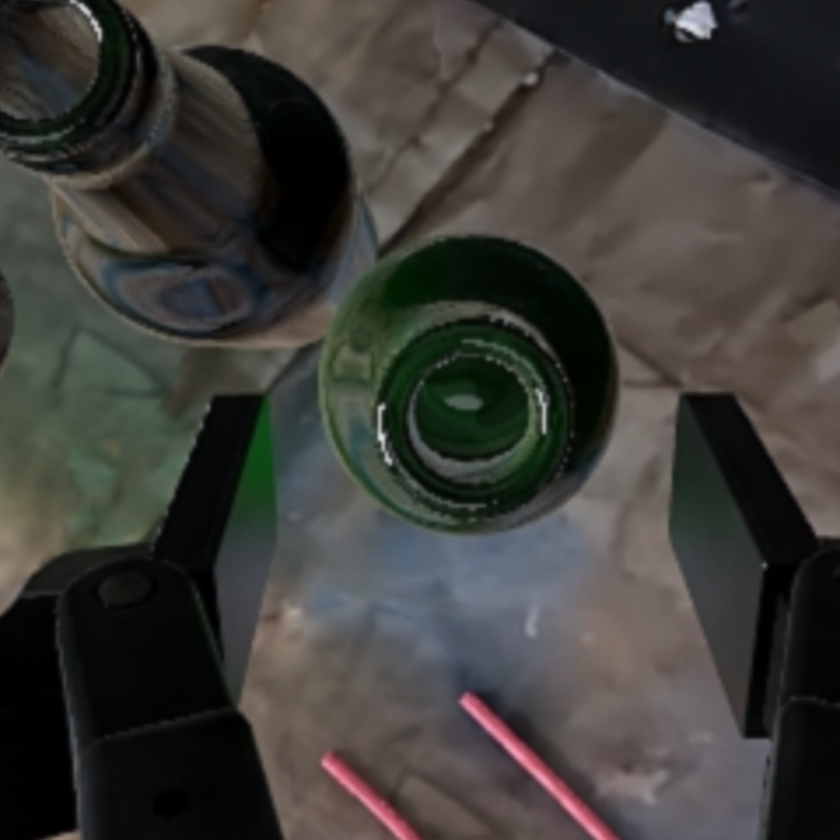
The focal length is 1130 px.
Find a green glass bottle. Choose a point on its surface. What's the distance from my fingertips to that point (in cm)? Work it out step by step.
Where the fingertips would meet: at (472, 447), depth ≈ 14.8 cm
Green glass bottle: at (442, 400), depth ≈ 39.3 cm
Ahead = object depth - fingertip depth = 39.3 - 14.8 = 24.5 cm
Right of the fingertips ≈ -0.1 cm
Down from the fingertips ≈ 1.7 cm
Straight-line distance = √(ahead² + right² + down²) = √(24.5² + (-0.1)² + 1.7²) = 24.6 cm
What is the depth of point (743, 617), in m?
0.114
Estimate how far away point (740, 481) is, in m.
0.120
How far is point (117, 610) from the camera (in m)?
0.095
